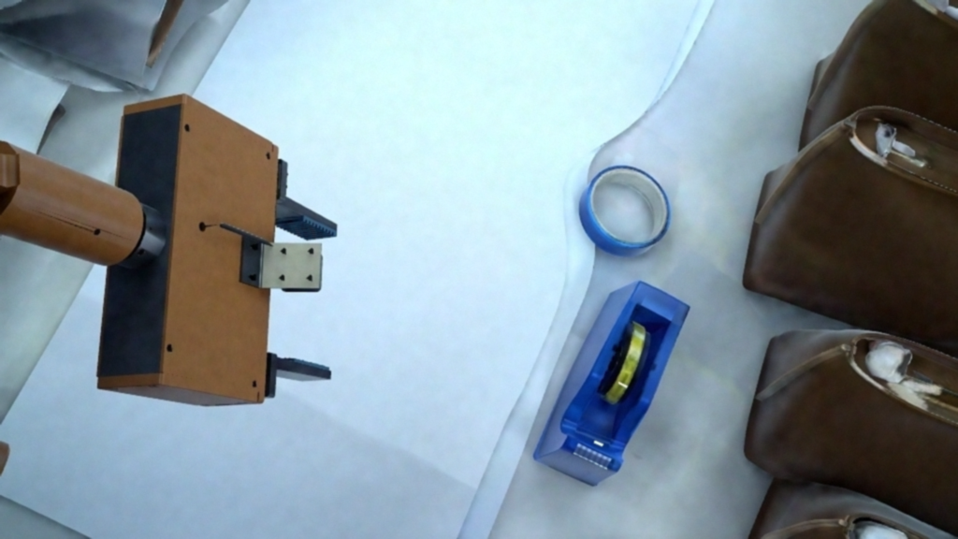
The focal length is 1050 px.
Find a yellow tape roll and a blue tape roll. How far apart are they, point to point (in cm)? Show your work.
Yellow tape roll: pixel (620, 375), depth ≈ 97.8 cm
Blue tape roll: pixel (587, 211), depth ≈ 108.8 cm
Difference in the image plane ≈ 16.0 cm
Depth difference = 108.8 − 97.8 = 11.0 cm
Total distance = √(difference in the image plane² + depth difference²) = √(16.0² + 11.0²) = 19.4 cm
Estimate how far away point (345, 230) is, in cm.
106.9
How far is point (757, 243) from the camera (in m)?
1.10
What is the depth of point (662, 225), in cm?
109.4
